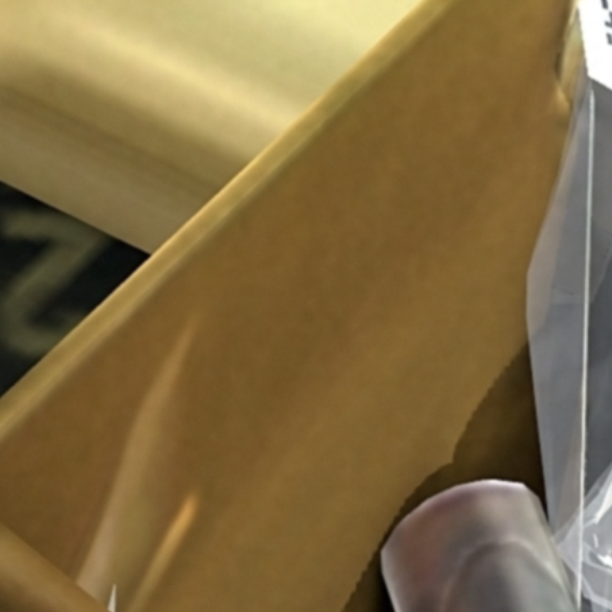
Which has the lower depth value, pixel (83,566) or pixel (488,449)? -> pixel (83,566)
how far away is pixel (277,555) from the camera in this shot -> 35.0 inches
the depth at pixel (432,595)? -> 36.0 inches
What's the depth of pixel (432,119) in this frame? -> 33.4 inches
What's the z-distance of pixel (166,577) from the camera? -> 33.5 inches
